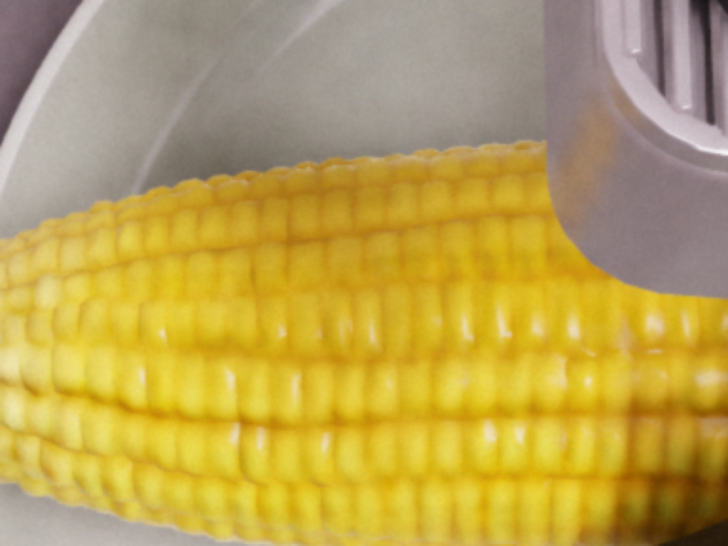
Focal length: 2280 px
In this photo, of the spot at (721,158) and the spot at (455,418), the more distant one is the spot at (455,418).
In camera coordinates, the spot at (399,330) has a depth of 10 in.
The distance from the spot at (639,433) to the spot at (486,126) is 3 in.
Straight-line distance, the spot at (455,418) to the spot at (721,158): 5 in.
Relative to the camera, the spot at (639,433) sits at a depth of 10 in.
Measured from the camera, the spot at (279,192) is 11 in away.
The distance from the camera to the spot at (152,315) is 10 in.
